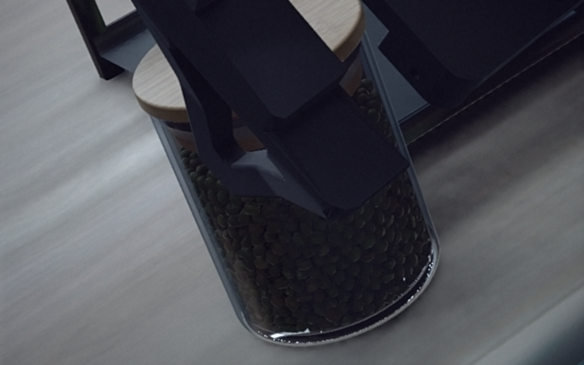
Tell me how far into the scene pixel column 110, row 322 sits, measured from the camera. ~52.8 centimetres
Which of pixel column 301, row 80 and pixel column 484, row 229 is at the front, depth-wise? Pixel column 301, row 80
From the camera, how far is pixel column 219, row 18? ~32.3 centimetres
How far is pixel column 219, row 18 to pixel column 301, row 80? ~2.0 centimetres
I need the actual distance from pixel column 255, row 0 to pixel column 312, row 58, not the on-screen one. ~1.6 centimetres
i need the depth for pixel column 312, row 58 ~32.5 centimetres
